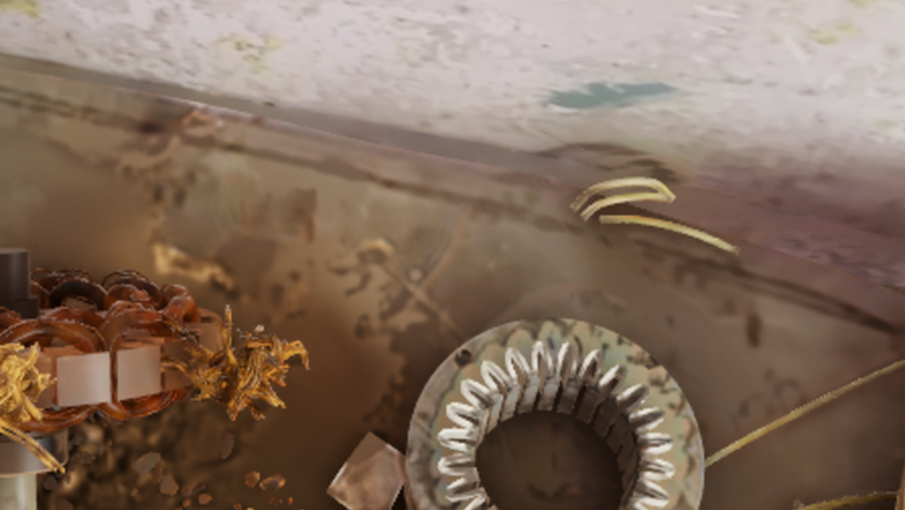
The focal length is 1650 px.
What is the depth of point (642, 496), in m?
0.506
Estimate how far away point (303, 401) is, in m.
0.554
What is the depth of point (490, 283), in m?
0.573
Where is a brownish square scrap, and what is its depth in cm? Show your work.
Location: (374, 462)
Endpoints: (345, 461), (397, 496)
Size in the image = √((397 - 345)² + (496 - 461)²) = 63 px
True size ≈ 2.1 cm
Depth = focal length × true size / size in the image = 1650 × 2.1 / 63 = 55.0 cm
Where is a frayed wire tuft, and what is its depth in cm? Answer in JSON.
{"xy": [268, 354], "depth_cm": 45.0}
